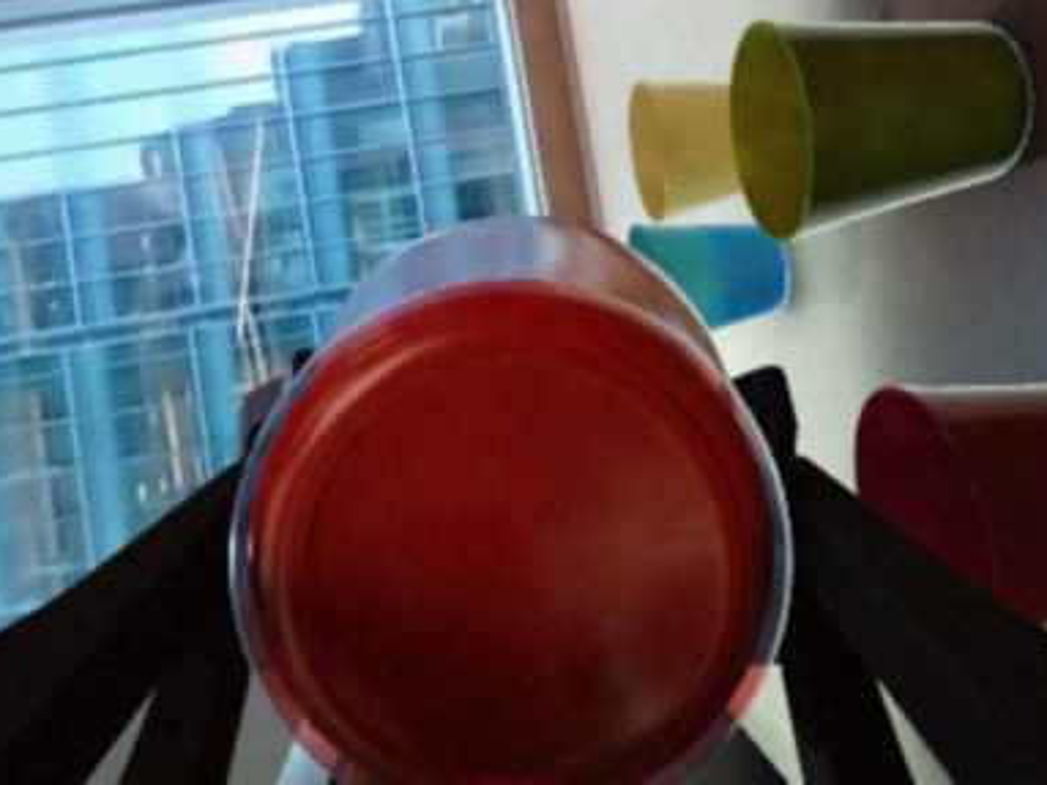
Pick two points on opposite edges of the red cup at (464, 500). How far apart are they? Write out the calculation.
Real size: about 5.1 cm
Opposite edges: (235, 500), (783, 500)
Size in pixels = 783 - 235 = 548 px
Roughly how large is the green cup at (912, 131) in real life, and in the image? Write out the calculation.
Real size: about 10.2 cm
Opposite edges: (729, 131), (1027, 131)
Size in pixels = 1027 - 729 = 298 px
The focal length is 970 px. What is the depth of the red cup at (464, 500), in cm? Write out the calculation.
Depth = focal length * real size / size in pixels = 970 * 5.1 / 548 = 9.0 cm
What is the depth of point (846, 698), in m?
0.097
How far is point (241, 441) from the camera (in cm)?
23.8
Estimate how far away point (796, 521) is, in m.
0.103
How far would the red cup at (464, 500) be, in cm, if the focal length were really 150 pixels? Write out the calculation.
Depth = focal length * real size / size in pixels = 150 * 5.1 / 548 = 1.4 cm
